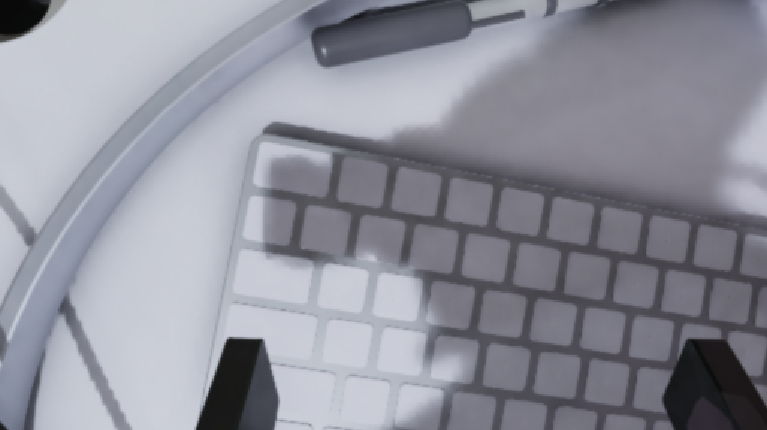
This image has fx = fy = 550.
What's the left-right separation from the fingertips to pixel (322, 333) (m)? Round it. 0.04 to the left
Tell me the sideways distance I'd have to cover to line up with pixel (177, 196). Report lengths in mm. 96 to the left
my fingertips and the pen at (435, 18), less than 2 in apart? No.
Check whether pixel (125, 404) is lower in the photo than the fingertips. Yes.
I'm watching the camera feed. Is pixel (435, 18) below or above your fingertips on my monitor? Above.
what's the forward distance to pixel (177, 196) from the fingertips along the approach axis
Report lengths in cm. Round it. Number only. 7
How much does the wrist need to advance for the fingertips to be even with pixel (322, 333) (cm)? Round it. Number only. 4
